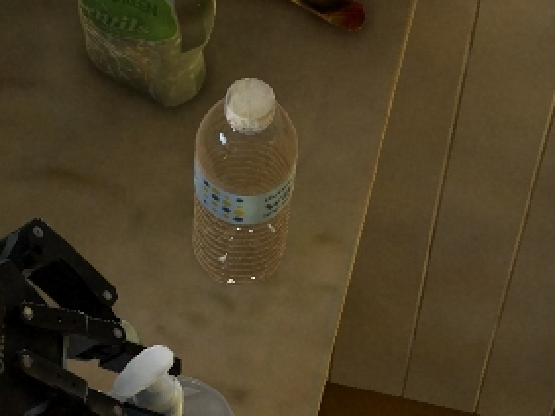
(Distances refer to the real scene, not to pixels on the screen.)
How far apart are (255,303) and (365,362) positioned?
89.9 cm

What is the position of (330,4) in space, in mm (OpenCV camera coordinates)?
(36, -139, 1702)

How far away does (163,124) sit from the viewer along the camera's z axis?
1.666m

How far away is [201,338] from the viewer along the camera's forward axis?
1595mm

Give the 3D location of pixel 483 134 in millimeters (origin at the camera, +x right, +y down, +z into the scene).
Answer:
(171, -61, 2054)

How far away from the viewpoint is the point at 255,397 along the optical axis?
157.7 centimetres

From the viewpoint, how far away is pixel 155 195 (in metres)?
1.641

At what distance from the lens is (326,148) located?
1662 millimetres

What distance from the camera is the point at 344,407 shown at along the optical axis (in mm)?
2544

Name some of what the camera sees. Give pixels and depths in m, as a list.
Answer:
- water bottle [257, 205]: 1.503 m
- reddish rod [334, 8]: 1.700 m

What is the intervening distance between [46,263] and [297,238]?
1.465 ft

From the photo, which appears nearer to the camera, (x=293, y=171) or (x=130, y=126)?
(x=293, y=171)

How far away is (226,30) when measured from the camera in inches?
67.01

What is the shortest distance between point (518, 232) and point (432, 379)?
34.8 centimetres

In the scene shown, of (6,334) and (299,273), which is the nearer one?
(6,334)

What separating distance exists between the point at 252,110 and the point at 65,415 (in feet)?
1.003

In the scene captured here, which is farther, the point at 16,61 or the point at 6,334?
the point at 16,61

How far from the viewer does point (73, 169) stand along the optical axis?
64.89 inches
